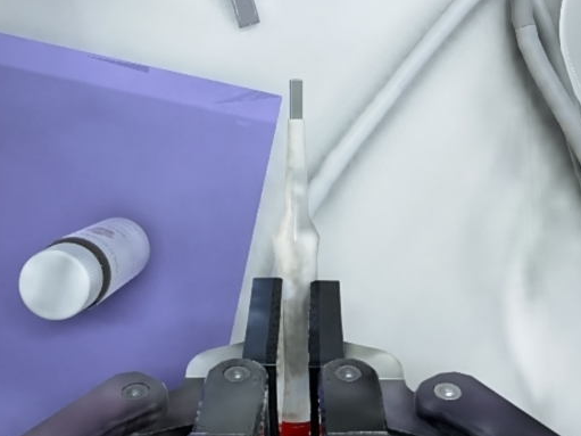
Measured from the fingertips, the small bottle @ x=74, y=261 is 3.0 inches away.
